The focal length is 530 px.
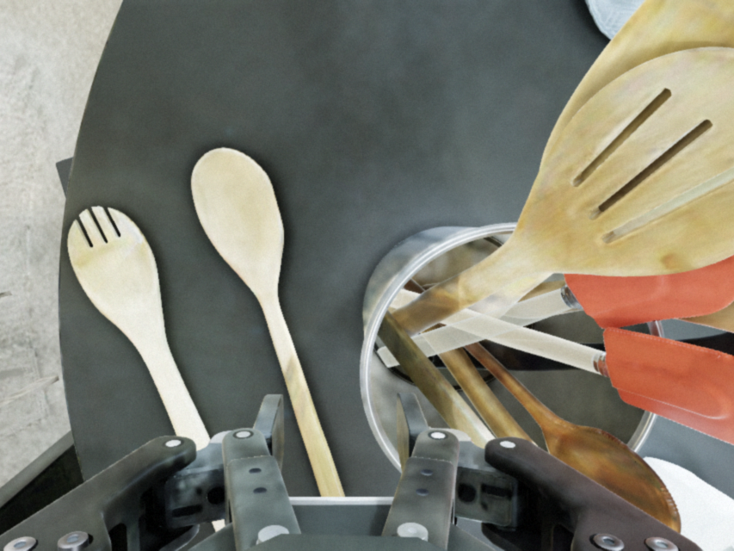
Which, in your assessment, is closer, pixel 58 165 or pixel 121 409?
pixel 121 409

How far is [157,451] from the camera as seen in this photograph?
0.454 feet

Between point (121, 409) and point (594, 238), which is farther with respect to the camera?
point (121, 409)

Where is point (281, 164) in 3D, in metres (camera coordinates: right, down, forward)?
(-0.064, -0.083, 0.395)

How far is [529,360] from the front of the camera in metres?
0.303

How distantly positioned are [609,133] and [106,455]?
0.418m

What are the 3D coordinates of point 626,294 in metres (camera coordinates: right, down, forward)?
(0.108, 0.008, 0.230)

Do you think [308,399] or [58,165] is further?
[58,165]

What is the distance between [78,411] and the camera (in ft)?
1.346

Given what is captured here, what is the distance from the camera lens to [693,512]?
35.6 centimetres

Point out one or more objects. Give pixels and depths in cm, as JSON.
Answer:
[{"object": "red spatula", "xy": [705, 381], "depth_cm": 21.8}, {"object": "wooden fork", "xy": [119, 280], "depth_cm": 39.3}, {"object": "utensil", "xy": [465, 371], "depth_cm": 32.6}]

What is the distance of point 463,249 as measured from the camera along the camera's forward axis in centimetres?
40.7

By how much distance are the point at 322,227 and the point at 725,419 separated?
27.0cm

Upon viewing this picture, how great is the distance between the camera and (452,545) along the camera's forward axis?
0.107 metres

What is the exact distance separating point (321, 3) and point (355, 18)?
0.088 ft

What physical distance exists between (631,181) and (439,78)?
0.239m

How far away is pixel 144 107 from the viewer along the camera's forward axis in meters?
0.385

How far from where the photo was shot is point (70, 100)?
1094 mm
